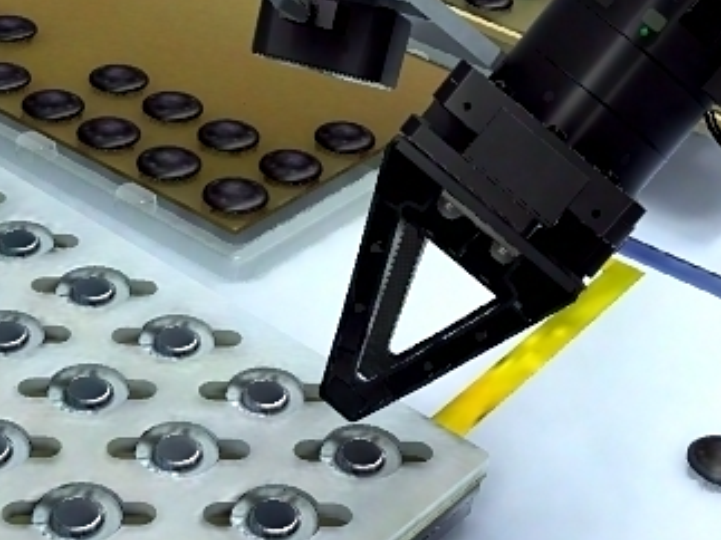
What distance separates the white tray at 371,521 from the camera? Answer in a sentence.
It's 51.1 centimetres away.

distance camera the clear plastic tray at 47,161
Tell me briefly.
73.4 centimetres.

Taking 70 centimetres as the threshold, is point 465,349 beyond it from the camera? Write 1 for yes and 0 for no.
0

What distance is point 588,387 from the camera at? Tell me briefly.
About 64.1 centimetres.

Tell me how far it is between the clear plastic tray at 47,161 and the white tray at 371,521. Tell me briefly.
Roughly 31.3 centimetres in a straight line.

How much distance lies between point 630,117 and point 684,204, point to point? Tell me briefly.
About 39.9 centimetres apart.

